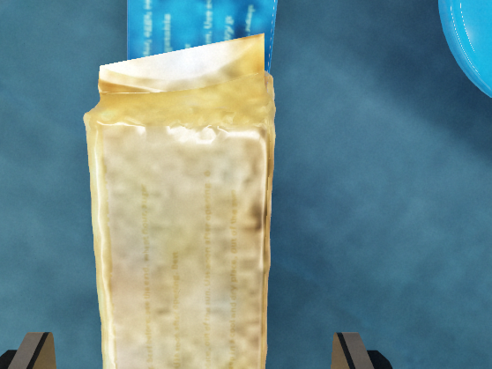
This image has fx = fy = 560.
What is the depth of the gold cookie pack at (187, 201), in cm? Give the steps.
Physical span: about 5.4 cm
Opposite edges: (91, 201), (271, 201)
Span in the image = 271 - 91 = 180 px
Depth = focal length * physical span / span in the image = 560 * 5.4 / 180 = 16.8 cm
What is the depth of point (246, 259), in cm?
17.3
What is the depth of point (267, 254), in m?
0.176
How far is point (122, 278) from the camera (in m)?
0.175
